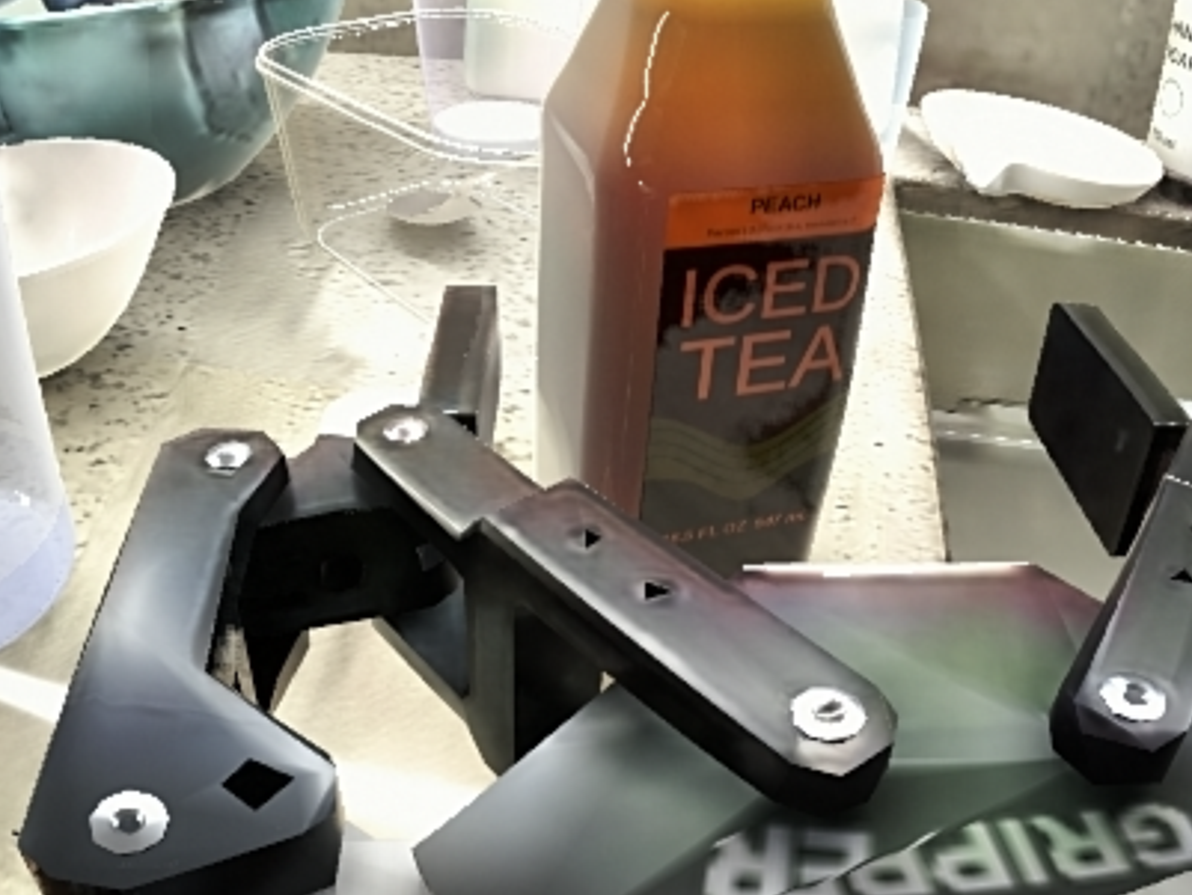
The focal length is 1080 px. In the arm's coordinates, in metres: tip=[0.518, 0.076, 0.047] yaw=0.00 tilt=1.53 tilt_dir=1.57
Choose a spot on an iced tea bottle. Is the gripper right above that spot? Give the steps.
Iced tea bottle: at (673, 111)
Going straight down, the gripper lands at: (697, 757)
Error right in the image ~ -0.015 m
Error up in the image ~ 0.036 m
Image right, in the arm's axes = (cos(yaw), sin(yaw)) = (cos(0.00), sin(0.00)) = (1.000, 0.000)
Image up, in the arm's axes = (-sin(yaw), cos(yaw)) = (0.000, 1.000)
Move = error right * image right + error up * image up = -0.015 * (1.000, 0.000) + 0.036 * (0.000, 1.000) = (-0.015, 0.036) m
Target = tip + move = (0.518, 0.076) + (-0.015, 0.036) = (0.503, 0.112) m
Distance to move = sqrt((-0.015)**2 + 0.036**2) = 0.039 m
Lined up (within 0.02 m)? 0.039 >= 0.02, so no
